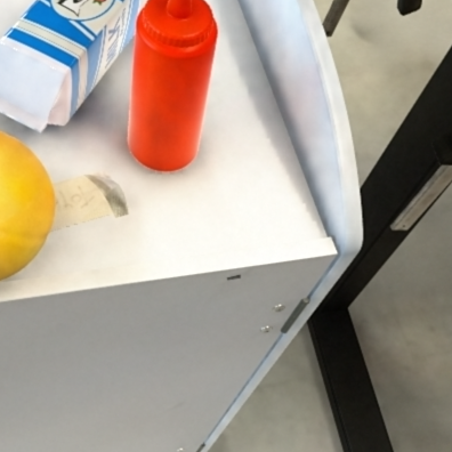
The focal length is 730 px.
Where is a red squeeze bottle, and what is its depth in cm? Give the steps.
Location: (166, 53)
Edge pixels: (132, 68), (210, 74)
Size in the image = √((210 - 132)² + (74 - 68)²) = 78 px
Physical size ≈ 3.4 cm
Depth = focal length · physical size / size in the image = 730 · 3.4 / 78 = 31.8 cm
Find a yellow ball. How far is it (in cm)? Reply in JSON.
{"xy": [0, 204], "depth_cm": 27.9}
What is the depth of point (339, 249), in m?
0.35
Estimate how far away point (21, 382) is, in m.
0.41
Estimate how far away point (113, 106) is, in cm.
38.6
